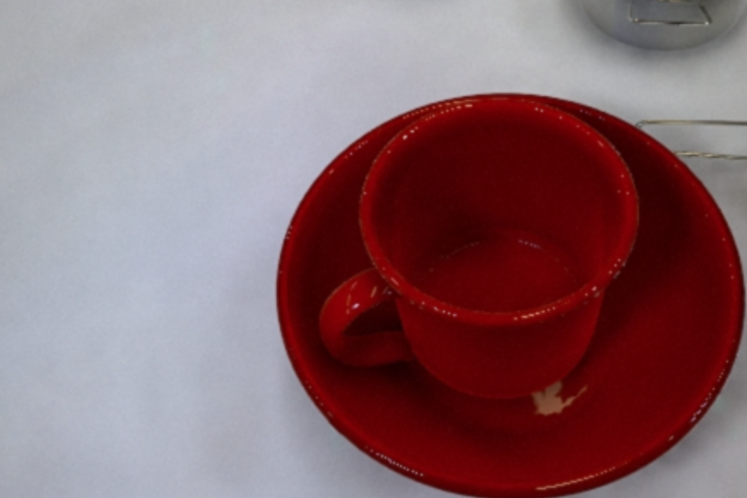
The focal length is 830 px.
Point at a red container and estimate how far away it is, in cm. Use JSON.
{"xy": [502, 205], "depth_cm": 34.3}
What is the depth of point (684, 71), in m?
0.41
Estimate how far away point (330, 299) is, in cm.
28.3
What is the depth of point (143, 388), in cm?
34.3
